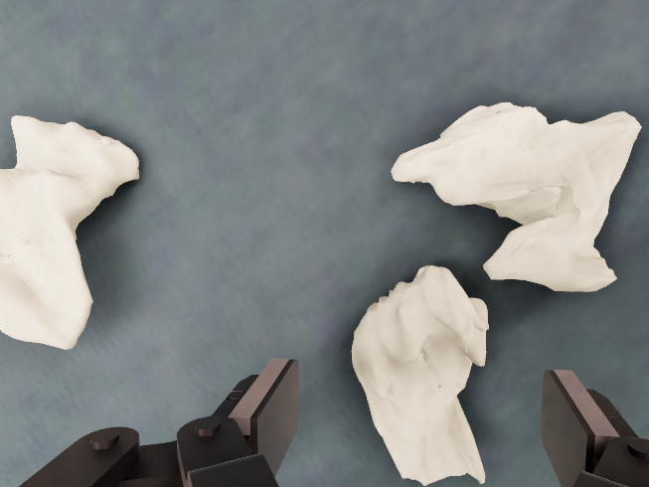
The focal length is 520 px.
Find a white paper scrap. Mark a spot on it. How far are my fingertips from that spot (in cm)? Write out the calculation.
Where the fingertips would meet: at (418, 394), depth ~ 14.9 cm
White paper scrap: at (425, 328), depth ~ 17.0 cm
Ahead = object depth - fingertip depth = 17.0 - 14.9 = 2.1 cm
Right of the fingertips ~ 0.4 cm
Down from the fingertips ~ -1.5 cm
Straight-line distance = sqrt(ahead**2 + right**2 + down**2) = sqrt(2.1**2 + 0.4**2 + (-1.5)**2) = 2.6 cm
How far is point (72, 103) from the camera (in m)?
0.188
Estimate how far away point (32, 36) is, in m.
0.186
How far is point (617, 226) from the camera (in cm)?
18.2
